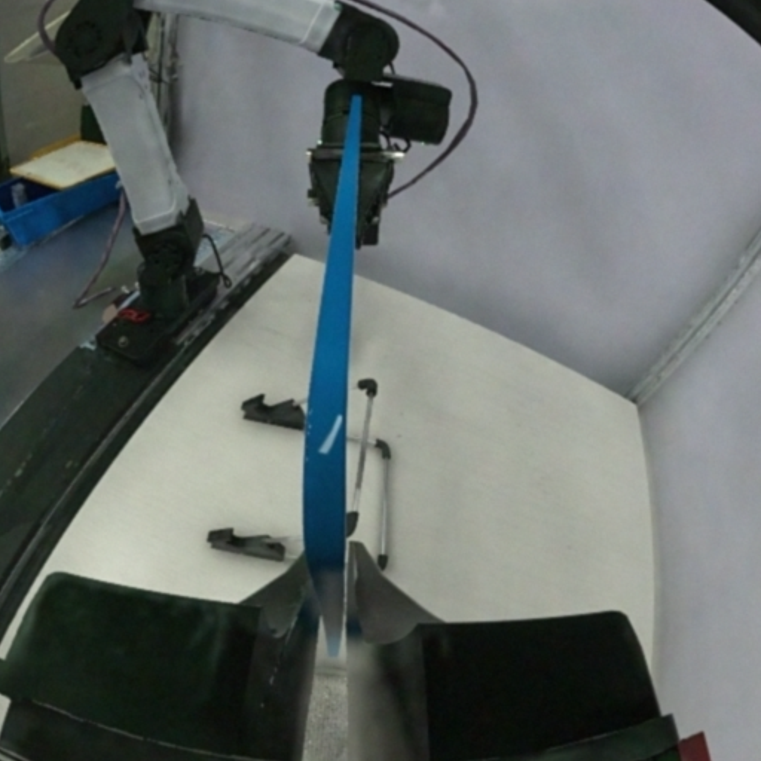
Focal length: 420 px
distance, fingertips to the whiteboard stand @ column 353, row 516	0.168 m
